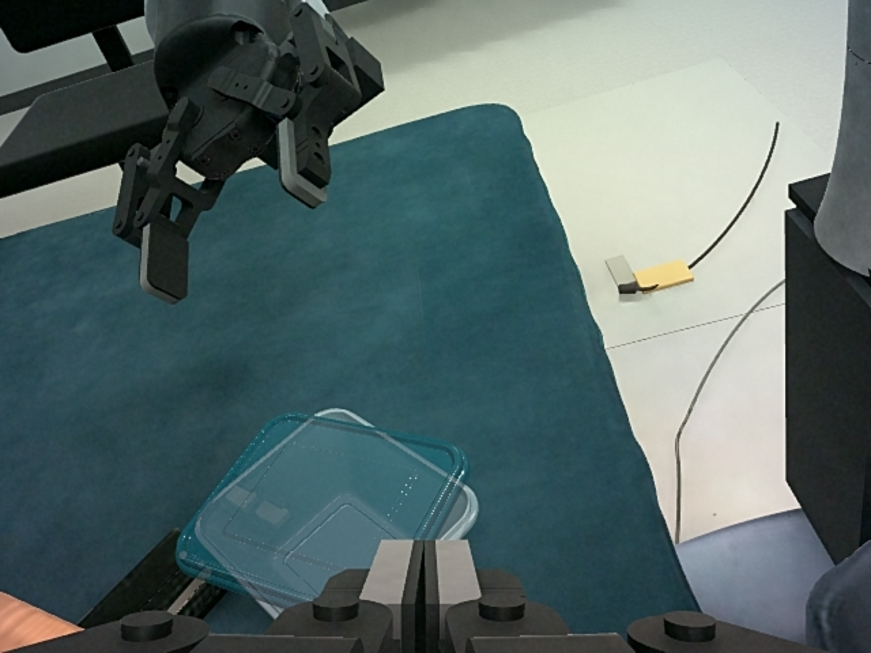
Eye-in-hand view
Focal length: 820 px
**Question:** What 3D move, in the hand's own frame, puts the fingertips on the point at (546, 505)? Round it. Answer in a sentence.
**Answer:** The TCP reaches the point at (546, 505) after a tool-frame translation of 0.07 metres to the right, 0.05 metres down and 0.36 metres forward.

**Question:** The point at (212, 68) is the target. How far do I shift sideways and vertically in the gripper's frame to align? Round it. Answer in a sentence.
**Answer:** Move 0.11 metres to the left and 0.19 metres up.

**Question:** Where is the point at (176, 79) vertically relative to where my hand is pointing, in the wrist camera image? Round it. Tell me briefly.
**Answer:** 0.18 metres up in the wrist view.

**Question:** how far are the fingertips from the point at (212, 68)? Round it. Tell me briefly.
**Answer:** Around 0.36 metres to the point at (212, 68).

